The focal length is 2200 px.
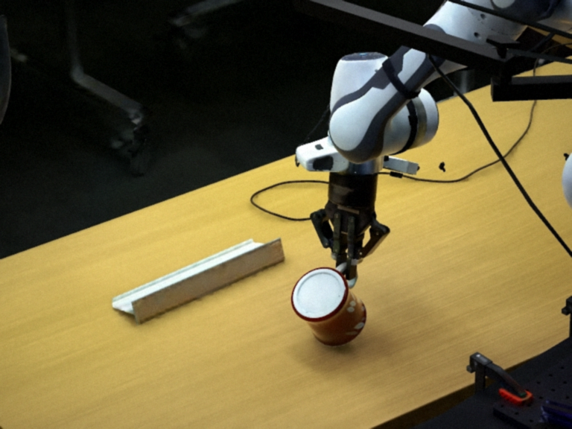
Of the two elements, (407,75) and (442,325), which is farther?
(442,325)

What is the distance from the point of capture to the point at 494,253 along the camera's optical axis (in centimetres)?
364.6

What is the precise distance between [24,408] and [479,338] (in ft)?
2.331

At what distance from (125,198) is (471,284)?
1898mm

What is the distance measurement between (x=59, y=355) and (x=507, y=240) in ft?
2.592

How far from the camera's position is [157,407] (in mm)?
3285

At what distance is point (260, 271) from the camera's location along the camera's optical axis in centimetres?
361.1

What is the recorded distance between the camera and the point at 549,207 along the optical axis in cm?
377.5

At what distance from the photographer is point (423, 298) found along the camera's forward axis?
139.00 inches

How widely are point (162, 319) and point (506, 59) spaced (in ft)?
4.335

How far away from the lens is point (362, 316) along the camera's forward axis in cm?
340.2

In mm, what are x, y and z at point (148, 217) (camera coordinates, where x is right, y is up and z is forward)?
(-236, -6, 3779)

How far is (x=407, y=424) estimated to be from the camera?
326.7 cm

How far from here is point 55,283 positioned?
141.70 inches

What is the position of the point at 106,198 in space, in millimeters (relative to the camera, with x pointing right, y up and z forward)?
(-434, 39, 5326)

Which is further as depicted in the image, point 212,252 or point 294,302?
point 212,252

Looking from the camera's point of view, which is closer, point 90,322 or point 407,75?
point 407,75
